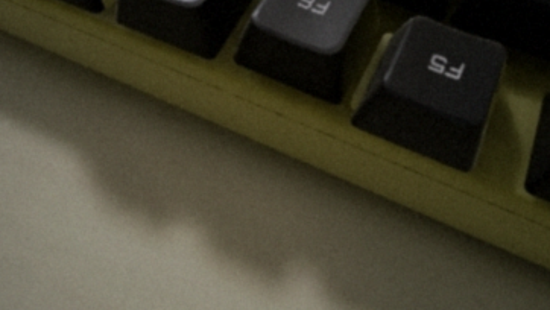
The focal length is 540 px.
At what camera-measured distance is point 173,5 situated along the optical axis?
77mm

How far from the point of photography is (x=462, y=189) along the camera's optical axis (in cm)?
8.0

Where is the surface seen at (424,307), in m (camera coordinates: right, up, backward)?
(0.024, -0.024, -0.088)

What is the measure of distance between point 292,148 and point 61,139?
43 millimetres

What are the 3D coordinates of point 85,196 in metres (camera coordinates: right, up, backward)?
(-0.033, -0.007, -0.093)

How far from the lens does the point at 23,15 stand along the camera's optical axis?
0.312 ft

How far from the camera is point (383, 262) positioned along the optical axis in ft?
0.297

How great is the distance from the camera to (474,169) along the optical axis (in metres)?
0.077

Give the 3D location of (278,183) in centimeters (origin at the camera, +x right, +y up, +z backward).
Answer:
(0.1, -0.5, -9.5)

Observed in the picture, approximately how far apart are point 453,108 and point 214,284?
4.6 centimetres

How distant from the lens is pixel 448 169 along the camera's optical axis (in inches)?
3.05

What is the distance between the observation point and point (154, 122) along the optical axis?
0.099 meters

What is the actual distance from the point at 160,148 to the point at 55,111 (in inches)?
0.86

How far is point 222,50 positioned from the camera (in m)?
0.085

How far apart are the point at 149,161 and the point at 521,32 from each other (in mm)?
64

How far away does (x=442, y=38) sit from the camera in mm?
76
